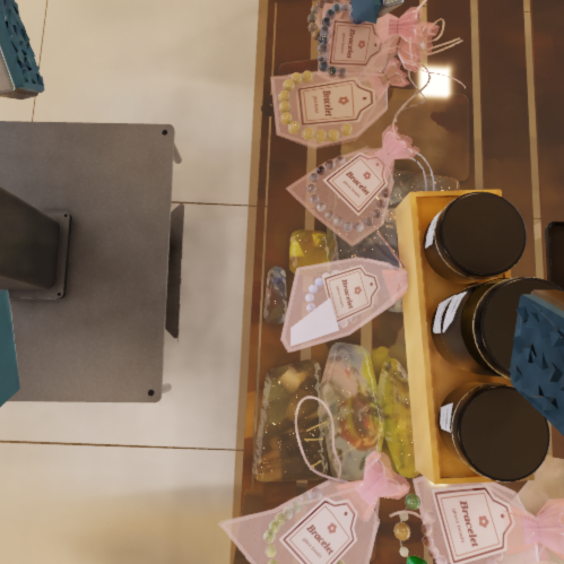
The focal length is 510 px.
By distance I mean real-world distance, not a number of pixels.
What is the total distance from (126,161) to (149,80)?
45.7 cm

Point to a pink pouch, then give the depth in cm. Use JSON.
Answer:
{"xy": [294, 544], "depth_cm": 41.8}

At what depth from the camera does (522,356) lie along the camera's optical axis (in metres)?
0.10

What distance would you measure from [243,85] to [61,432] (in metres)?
1.02

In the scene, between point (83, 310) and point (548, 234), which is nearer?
point (548, 234)

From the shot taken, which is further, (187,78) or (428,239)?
(187,78)

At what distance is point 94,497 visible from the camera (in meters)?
1.23

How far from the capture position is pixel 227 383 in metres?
1.27

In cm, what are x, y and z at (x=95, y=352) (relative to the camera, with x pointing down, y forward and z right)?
(13.6, 98.6, -36.2)

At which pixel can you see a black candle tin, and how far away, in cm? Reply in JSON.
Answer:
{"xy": [441, 270], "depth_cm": 40.6}

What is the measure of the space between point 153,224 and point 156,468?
61.0cm

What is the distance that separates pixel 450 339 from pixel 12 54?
30.1cm

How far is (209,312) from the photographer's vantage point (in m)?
1.29

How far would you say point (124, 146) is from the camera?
104.5 cm

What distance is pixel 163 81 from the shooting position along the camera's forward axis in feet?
4.53

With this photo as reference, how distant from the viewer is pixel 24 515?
121.8cm

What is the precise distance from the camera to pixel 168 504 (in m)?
1.23

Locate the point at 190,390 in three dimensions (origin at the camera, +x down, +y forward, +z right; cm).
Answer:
(26.9, 126.7, -22.8)

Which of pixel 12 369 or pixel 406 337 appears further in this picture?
pixel 406 337
